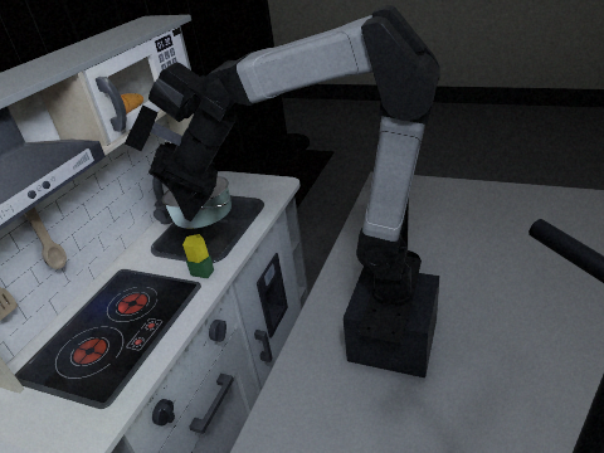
Operator: Which of the wooden spoon at (x=50, y=252) and pixel (x=254, y=162) is the camera farther from?
Robot: pixel (x=254, y=162)
Operator: How far off is pixel (x=240, y=13) from whoever took this picture in inches? Roughly is fine.
Robot: 86 inches
Operator: distance camera pixel (x=413, y=429)
Report lengths in inches. Roughly is fine.
Robot: 29 inches
Operator: Can you estimate how far the yellow block at (x=198, y=244) is from pixel (x=399, y=55) in inches? Roughly is fine.
Robot: 20 inches
